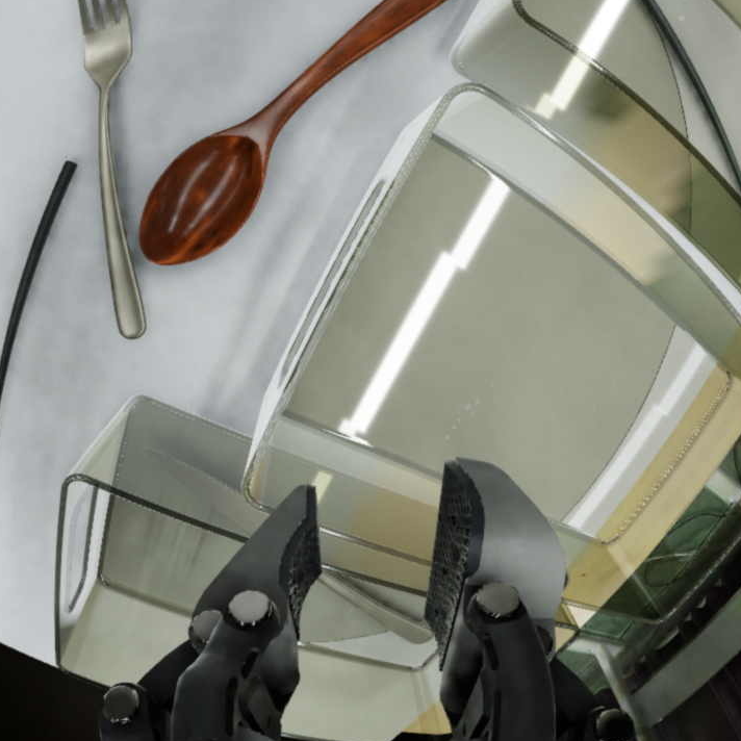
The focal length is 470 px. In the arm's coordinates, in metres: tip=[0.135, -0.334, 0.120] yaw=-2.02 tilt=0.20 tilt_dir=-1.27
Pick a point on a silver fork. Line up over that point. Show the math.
Silver fork: at (109, 52)
Spot straight below the gripper: (354, 371)
Offset right in the picture ≈ -0.109 m
Offset up in the picture ≈ 0.160 m
Picture right, in the arm's axes = (cos(yaw), sin(yaw)) = (cos(-2.02), sin(-2.02)) = (-0.434, -0.901)
Picture up, in the arm's axes = (-sin(yaw), cos(yaw)) = (0.901, -0.434)
Move = offset right × picture right + offset up × picture up = -0.109 × (-0.434, -0.901) + 0.160 × (0.901, -0.434) = (0.191, 0.029) m
Goal = tip + move = (0.135, -0.334) + (0.191, 0.029) = (0.326, -0.305) m
Distance to move = √(0.191² + 0.029²) = 0.193 m
Lined up already (within 0.02 m)? 0.193 ≥ 0.02, so no
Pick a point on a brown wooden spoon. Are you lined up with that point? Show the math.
Brown wooden spoon: at (210, 199)
Spot straight below the gripper: (354, 371)
Offset right in the picture ≈ -0.062 m
Offset up in the picture ≈ 0.082 m
Picture right, in the arm's axes = (cos(yaw), sin(yaw)) = (cos(-2.02), sin(-2.02)) = (-0.434, -0.901)
Picture up, in the arm's axes = (-sin(yaw), cos(yaw)) = (0.901, -0.434)
Move = offset right × picture right + offset up × picture up = -0.062 × (-0.434, -0.901) + 0.082 × (0.901, -0.434) = (0.101, 0.020) m
Goal = tip + move = (0.135, -0.334) + (0.101, 0.020) = (0.236, -0.314) m
Distance to move = √(0.101² + 0.020²) = 0.103 m
Lined up (within 0.02 m)? 0.103 ≥ 0.02, so no
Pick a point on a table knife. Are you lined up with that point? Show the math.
Table knife: at (405, 632)
Spot straight below the gripper: (354, 371)
Offset right in the picture ≈ 0.032 m
Offset up in the picture ≈ -0.188 m
Picture right, in the arm's axes = (cos(yaw), sin(yaw)) = (cos(-2.02), sin(-2.02)) = (-0.434, -0.901)
Picture up, in the arm's axes = (-sin(yaw), cos(yaw)) = (0.901, -0.434)
Move = offset right × picture right + offset up × picture up = 0.032 × (-0.434, -0.901) + (-0.188) × (0.901, -0.434) = (-0.183, 0.053) m
Goal = tip + move = (0.135, -0.334) + (-0.183, 0.053) = (-0.048, -0.281) m
Distance to move = √((-0.183)² + 0.053²) = 0.191 m
Lined up (within 0.02 m)? 0.191 ≥ 0.02, so no
